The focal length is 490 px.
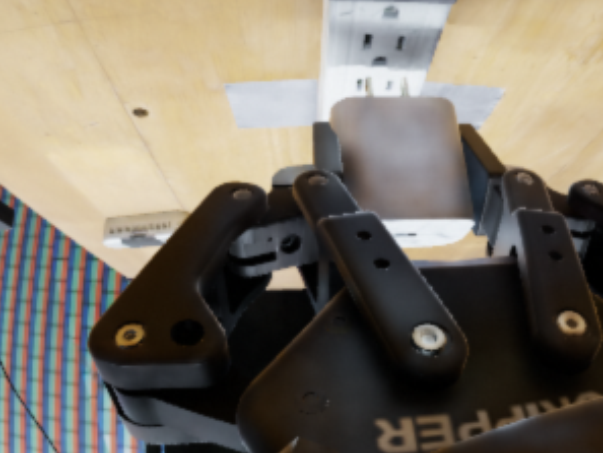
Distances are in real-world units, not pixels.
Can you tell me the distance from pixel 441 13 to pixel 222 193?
10.1 cm

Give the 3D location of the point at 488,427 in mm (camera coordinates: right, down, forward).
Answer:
(27, 30, 64)

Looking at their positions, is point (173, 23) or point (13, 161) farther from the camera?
point (13, 161)

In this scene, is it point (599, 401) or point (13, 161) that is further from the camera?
point (13, 161)

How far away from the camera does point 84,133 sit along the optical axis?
276 millimetres

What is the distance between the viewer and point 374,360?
0.250 ft

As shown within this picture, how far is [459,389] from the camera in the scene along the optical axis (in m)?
0.071

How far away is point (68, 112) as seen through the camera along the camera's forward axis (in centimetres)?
25.3

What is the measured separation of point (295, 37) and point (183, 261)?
0.145 meters

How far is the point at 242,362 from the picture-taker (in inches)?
29.58

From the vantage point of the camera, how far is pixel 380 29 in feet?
0.532

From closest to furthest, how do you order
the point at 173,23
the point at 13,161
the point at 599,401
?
1. the point at 599,401
2. the point at 173,23
3. the point at 13,161

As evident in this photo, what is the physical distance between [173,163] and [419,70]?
193 mm

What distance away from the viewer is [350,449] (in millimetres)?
63

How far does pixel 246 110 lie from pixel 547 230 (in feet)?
0.650

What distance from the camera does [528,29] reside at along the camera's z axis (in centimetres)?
19.6

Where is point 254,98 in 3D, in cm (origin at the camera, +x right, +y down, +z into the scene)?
(-2.5, -6.7, 25.2)

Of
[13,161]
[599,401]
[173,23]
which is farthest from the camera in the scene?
[13,161]

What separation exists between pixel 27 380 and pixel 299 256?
931 mm

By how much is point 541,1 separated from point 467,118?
0.103 m

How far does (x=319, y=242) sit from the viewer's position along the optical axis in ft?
0.337

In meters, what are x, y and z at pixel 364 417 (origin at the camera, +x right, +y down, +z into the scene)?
(0.009, 0.028, 0.067)
